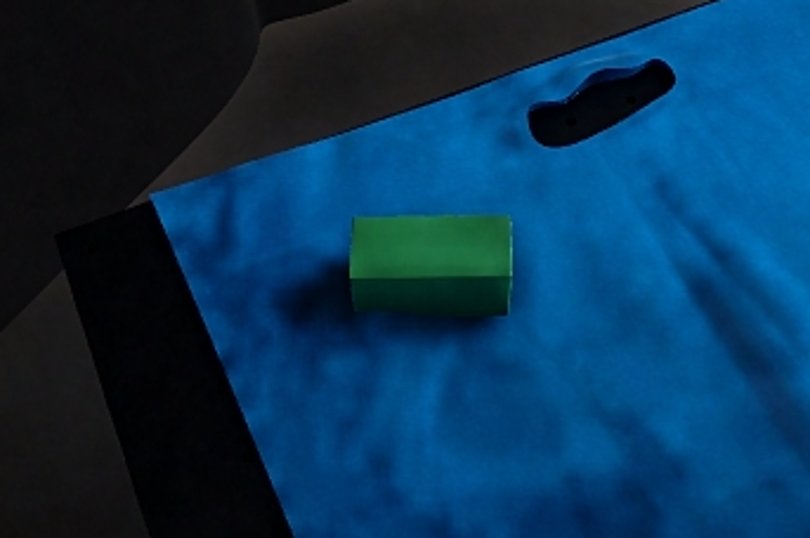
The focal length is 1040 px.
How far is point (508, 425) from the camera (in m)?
0.376
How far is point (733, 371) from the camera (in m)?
0.385
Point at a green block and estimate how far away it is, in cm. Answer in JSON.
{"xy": [409, 279], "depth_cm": 37.8}
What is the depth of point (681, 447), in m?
0.369
